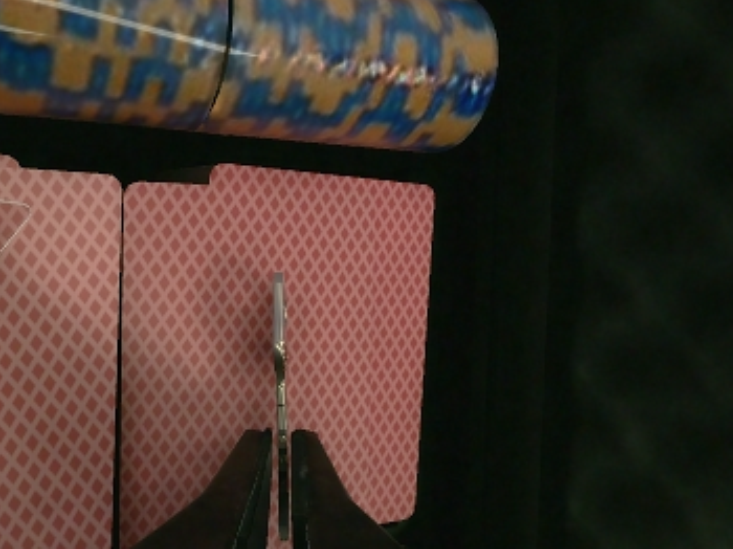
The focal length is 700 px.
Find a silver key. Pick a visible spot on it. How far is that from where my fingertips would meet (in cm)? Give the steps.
Where the fingertips would meet: at (284, 420), depth ≈ 14.0 cm
Silver key: at (279, 288), depth ≈ 13.7 cm
Ahead = object depth - fingertip depth = 13.7 - 14.0 = -0.3 cm
Right of the fingertips ≈ -0.1 cm
Down from the fingertips ≈ -2.7 cm
Distance = √(ahead² + right² + down²) = √((-0.3)² + (-0.1)² + (-2.7)²) = 2.7 cm
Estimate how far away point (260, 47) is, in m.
0.134
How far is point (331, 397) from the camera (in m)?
0.170
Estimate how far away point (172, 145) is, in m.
0.150
